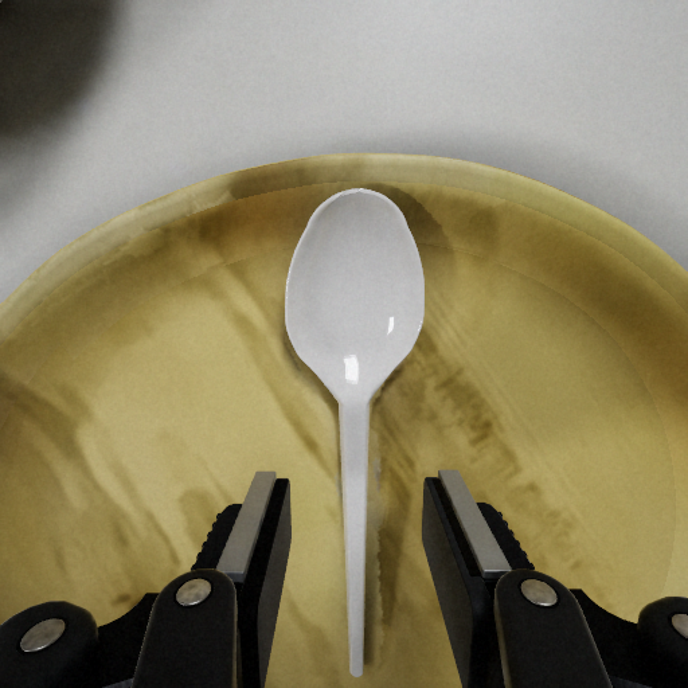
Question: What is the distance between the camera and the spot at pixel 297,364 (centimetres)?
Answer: About 12.5 cm

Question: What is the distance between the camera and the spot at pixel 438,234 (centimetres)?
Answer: About 11.1 cm

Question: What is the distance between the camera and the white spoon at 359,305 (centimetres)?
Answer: About 11.8 cm

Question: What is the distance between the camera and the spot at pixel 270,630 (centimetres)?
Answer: About 7.6 cm

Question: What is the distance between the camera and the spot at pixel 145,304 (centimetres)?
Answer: About 11.7 cm

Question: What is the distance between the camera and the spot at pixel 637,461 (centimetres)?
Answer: About 13.3 cm

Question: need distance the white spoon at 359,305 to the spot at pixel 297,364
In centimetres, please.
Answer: About 2.6 cm

